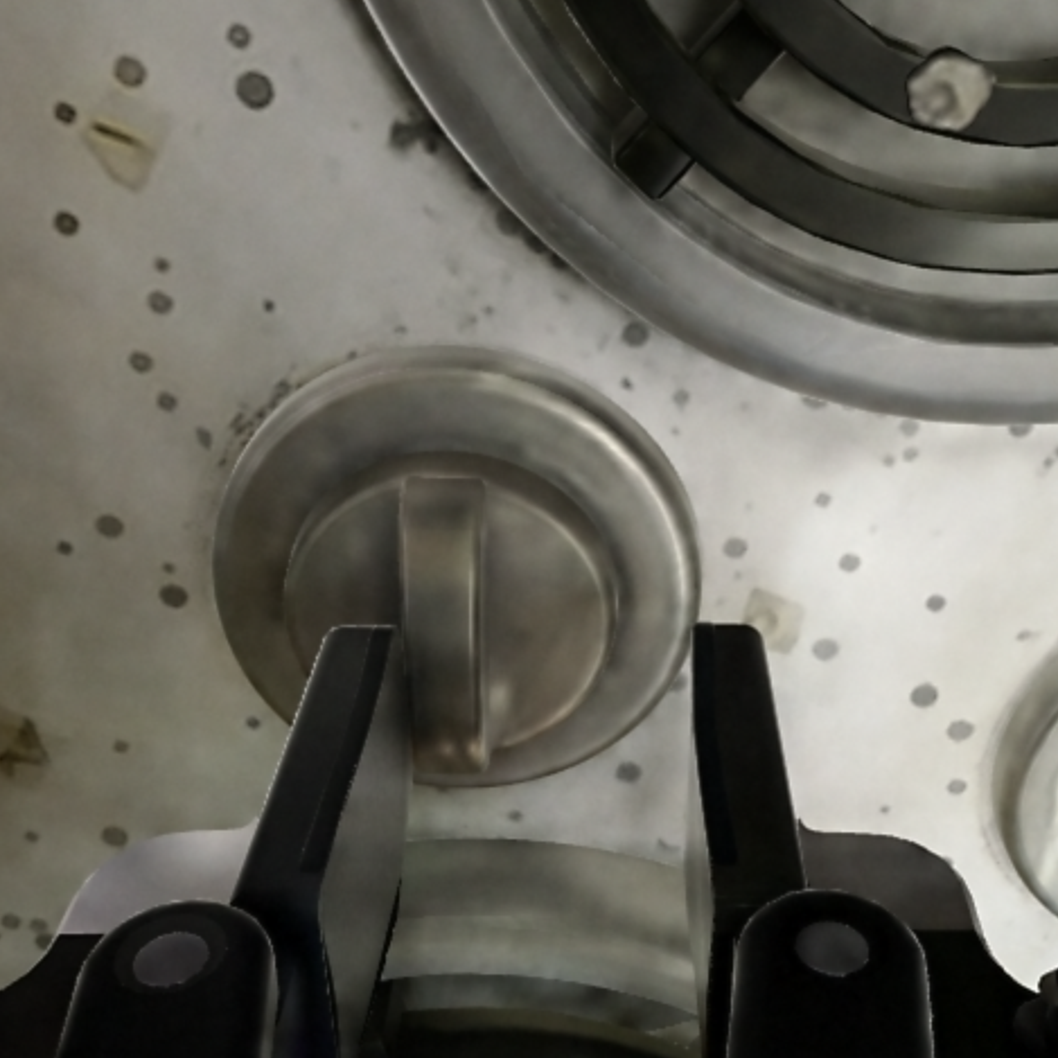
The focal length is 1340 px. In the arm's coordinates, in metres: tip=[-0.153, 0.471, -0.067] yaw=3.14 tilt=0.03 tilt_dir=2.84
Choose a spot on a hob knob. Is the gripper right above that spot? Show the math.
Hob knob: at (535, 607)
Going straight down, the gripper lands at: (553, 644)
Gap right in the image ≈ -0.002 m
Gap up in the image ≈ 0.005 m
Image right, in the arm's axes = (cos(yaw), sin(yaw)) = (cos(3.14), sin(3.14)) = (-1.000, 0.002)
Image up, in the arm's axes = (-sin(yaw), cos(yaw)) = (-0.002, -1.000)
Move = gap right * image right + gap up * image up = -0.002 * (-1.000, 0.002) + 0.005 * (-0.002, -1.000) = (0.002, -0.005) m
New position = tip + move = (-0.153, 0.471) + (0.002, -0.005) = (-0.151, 0.466) m
Distance to move = sqrt(0.002^2 + (-0.005)^2) = 0.005 m
Lined up (within 0.02 m)? 0.005 < 0.02, so yes
